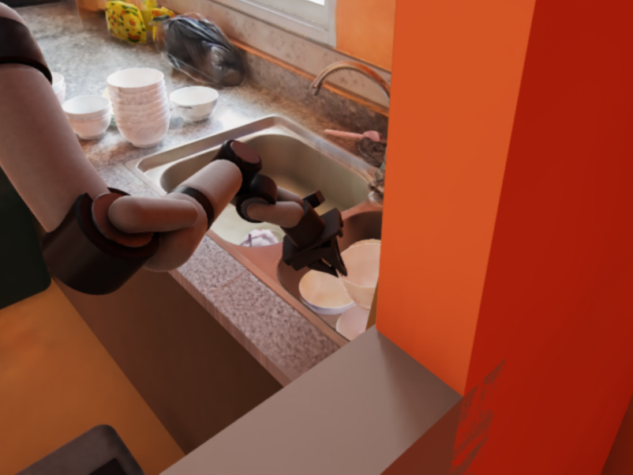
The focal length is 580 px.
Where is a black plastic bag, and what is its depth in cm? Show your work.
Position in the image: (215, 60)
Opposite edges: (181, 70), (215, 26)
Size in pixels = √((215 − 181)² + (70 − 26)²) = 56 px
True size ≈ 16.4 cm
Distance = focal length × true size / size in pixels = 580 × 16.4 / 56 = 169.9 cm
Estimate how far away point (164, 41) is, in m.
1.719
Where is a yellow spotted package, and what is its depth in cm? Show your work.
Position in the image: (128, 30)
Opposite edges: (123, 1), (127, 41)
Size in pixels = √((127 − 123)² + (41 − 1)²) = 40 px
True size ≈ 12.6 cm
Distance = focal length × true size / size in pixels = 580 × 12.6 / 40 = 182.7 cm
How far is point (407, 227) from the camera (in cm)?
44.6
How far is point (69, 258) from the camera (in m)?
0.526
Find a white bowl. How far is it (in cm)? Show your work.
Position in the image: (196, 112)
Opposite edges: (172, 105), (216, 105)
Size in pixels = 216 − 172 = 44 px
True size ≈ 10.4 cm
Distance = focal length × true size / size in pixels = 580 × 10.4 / 44 = 137.1 cm
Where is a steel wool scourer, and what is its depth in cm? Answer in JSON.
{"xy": [368, 148], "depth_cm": 132.8}
